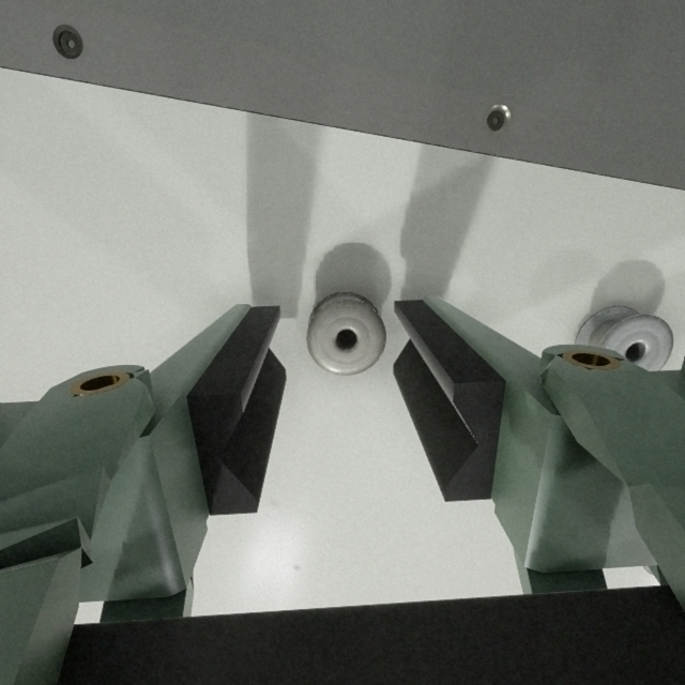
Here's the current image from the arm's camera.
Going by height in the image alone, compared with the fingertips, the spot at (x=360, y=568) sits lower.
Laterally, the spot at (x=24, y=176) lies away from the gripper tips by 8.1 cm to the left.
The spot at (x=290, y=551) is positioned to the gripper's left.
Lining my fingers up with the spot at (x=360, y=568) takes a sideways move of 0.8 cm to the right.
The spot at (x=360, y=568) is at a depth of 14.9 cm.
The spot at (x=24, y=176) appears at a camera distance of 9.7 cm.
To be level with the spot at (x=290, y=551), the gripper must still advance 1.3 cm.
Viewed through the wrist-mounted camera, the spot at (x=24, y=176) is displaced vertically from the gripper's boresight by 4.2 cm up.
